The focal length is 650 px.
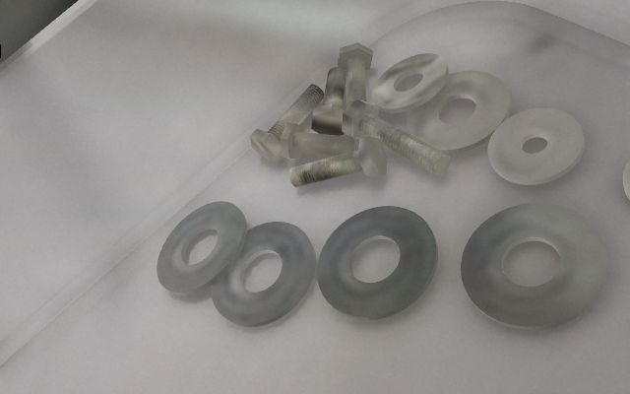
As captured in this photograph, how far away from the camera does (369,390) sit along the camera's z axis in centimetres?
13.8

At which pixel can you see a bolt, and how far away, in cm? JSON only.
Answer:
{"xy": [291, 146], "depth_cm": 17.9}

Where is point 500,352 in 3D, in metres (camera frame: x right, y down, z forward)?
(0.037, 0.031, 0.130)

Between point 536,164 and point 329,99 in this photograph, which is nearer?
point 536,164

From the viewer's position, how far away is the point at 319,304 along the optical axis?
0.510ft

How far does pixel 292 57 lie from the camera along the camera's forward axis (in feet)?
0.625

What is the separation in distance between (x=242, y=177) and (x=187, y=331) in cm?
4.9

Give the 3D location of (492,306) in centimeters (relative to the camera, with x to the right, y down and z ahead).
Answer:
(3.6, 2.2, 13.1)

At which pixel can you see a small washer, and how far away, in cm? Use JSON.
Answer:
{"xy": [547, 128], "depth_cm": 15.1}

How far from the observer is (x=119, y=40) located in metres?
0.164

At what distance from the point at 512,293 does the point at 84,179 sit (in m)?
0.114

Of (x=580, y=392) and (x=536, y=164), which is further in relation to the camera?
(x=536, y=164)

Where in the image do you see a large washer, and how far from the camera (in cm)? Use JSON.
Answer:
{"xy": [400, 287], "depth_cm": 14.3}

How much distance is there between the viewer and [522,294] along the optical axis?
0.130 meters

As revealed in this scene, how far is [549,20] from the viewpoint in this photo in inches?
6.87

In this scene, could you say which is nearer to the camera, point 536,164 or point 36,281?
point 536,164

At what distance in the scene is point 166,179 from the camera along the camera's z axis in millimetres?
189

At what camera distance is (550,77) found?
0.165 meters

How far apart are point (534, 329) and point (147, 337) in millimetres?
99

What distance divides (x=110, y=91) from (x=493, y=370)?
115 millimetres
